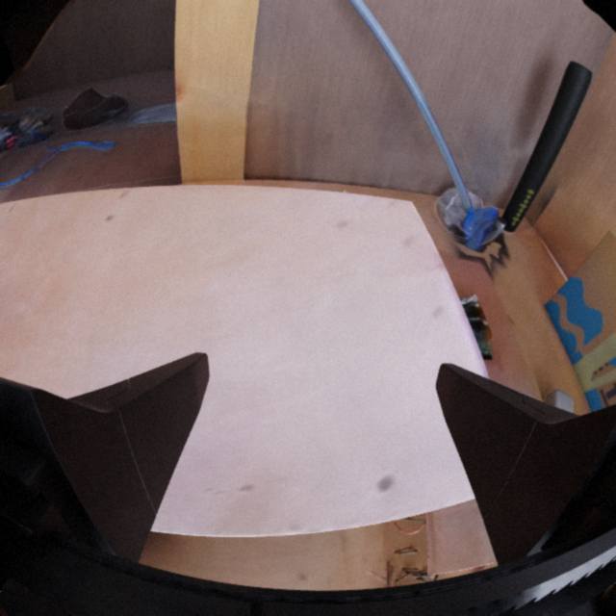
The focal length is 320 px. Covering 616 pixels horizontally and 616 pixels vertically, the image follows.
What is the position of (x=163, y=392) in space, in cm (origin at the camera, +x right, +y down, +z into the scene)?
(-3.8, 2.2, 7.6)

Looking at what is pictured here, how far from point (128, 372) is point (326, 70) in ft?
2.328

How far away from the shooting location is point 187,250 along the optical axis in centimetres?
24.5

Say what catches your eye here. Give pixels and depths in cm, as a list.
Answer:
- long black tube [548, 150]: 59.4 cm

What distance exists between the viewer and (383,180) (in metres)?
0.837

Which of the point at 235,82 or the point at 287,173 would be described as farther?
the point at 287,173

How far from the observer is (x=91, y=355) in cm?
18.2

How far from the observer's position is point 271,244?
0.862 ft

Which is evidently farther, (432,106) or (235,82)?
(432,106)

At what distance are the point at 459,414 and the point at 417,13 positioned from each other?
79.6 centimetres

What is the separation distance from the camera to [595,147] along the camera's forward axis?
1.983 feet

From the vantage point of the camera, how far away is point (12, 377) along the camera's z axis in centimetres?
15.7

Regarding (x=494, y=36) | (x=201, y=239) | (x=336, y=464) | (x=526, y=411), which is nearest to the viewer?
(x=526, y=411)

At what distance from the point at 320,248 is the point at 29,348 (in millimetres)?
251

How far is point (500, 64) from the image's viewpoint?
1.787 ft

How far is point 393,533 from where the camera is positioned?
355 mm

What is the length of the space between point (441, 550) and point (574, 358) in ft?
1.920

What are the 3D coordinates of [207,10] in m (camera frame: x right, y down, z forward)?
(-0.201, -0.595, 0.421)
